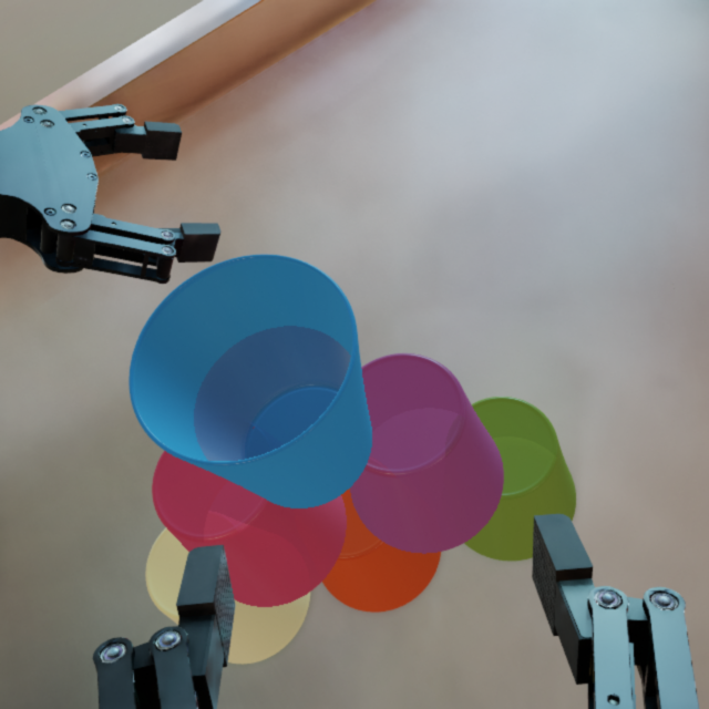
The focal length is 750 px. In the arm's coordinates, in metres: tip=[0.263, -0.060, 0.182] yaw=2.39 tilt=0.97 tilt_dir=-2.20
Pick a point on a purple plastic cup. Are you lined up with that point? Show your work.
Purple plastic cup: pixel (421, 422)
Going straight down, the gripper lands at: (477, 684)
Gap right in the picture ≈ 0.004 m
Gap up in the picture ≈ 0.084 m
Picture right, in the arm's axes = (cos(yaw), sin(yaw)) = (cos(2.39), sin(2.39)) = (-0.731, 0.683)
Picture up, in the arm's axes = (-sin(yaw), cos(yaw)) = (-0.683, -0.731)
Move = gap right · picture right + gap up · picture up = 0.004 · (-0.731, 0.683) + 0.084 · (-0.683, -0.731) = (-0.060, -0.059) m
Target = tip + move = (0.263, -0.060) + (-0.060, -0.059) = (0.203, -0.119) m
Distance to move = √((-0.060)² + (-0.059)²) = 0.084 m
Lined up (within 0.02 m)? 0.084 ≥ 0.02, so no
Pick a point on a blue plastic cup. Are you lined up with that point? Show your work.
Blue plastic cup: pixel (280, 392)
Going straight down, the gripper lands at: (477, 684)
Gap right in the picture ≈ -0.043 m
Gap up in the picture ≈ 0.086 m
Picture right, in the arm's axes = (cos(yaw), sin(yaw)) = (cos(2.39), sin(2.39)) = (-0.731, 0.683)
Picture up, in the arm's axes = (-sin(yaw), cos(yaw)) = (-0.683, -0.731)
Move = gap right · picture right + gap up · picture up = -0.043 · (-0.731, 0.683) + 0.086 · (-0.683, -0.731) = (-0.027, -0.092) m
Target = tip + move = (0.263, -0.060) + (-0.027, -0.092) = (0.236, -0.152) m
Distance to move = √((-0.027)² + (-0.092)²) = 0.096 m
Lined up (within 0.02 m)? 0.096 ≥ 0.02, so no
